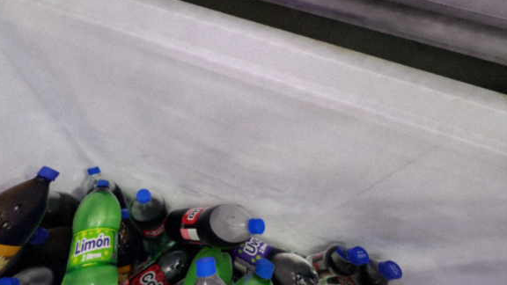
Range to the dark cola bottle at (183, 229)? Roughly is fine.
Close to 47 centimeters.
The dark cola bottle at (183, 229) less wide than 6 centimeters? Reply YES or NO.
NO
